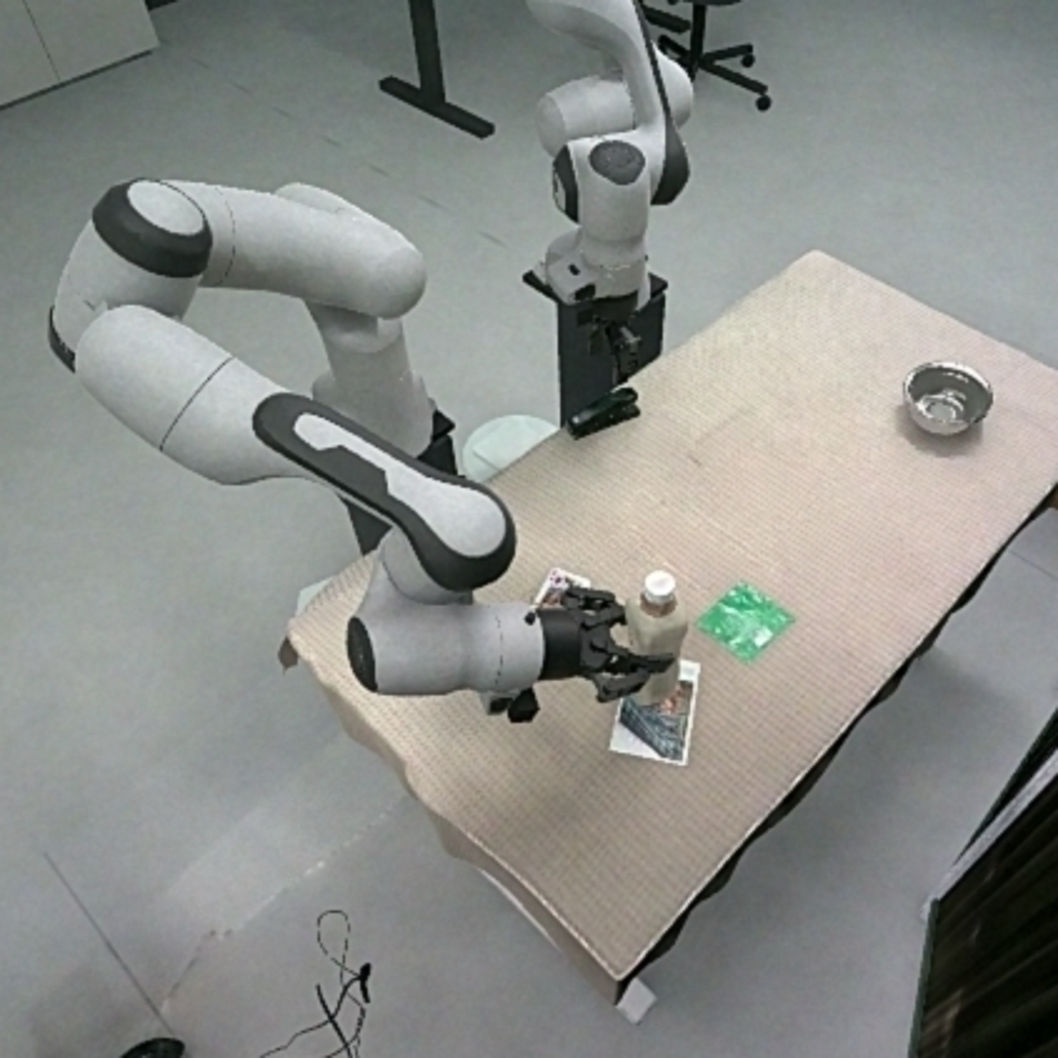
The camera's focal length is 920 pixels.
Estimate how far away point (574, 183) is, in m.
1.159
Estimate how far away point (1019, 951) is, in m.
1.134
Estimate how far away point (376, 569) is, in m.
0.888
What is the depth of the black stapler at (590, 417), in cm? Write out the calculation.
Real size ≈ 12.0 cm
Edges: (565, 427), (637, 399)
Size in pixels = √((637 - 565)² + (427 - 399)²) = 77 px
Distance = focal length × real size / size in pixels = 920 × 12.0 / 77 = 143.4 cm
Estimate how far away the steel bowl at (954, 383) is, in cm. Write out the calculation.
Real size ≈ 12.6 cm
Edges: (905, 393), (992, 393)
Size in pixels = 992 - 905 = 87 px
Distance = focal length × real size / size in pixels = 920 × 12.6 / 87 = 133.2 cm
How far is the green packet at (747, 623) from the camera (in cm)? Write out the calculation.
Real size ≈ 8.8 cm
Edges: (721, 598), (768, 644)
Size in pixels = √((768 - 721)² + (644 - 598)²) = 66 px
Distance = focal length × real size / size in pixels = 920 × 8.8 / 66 = 122.7 cm
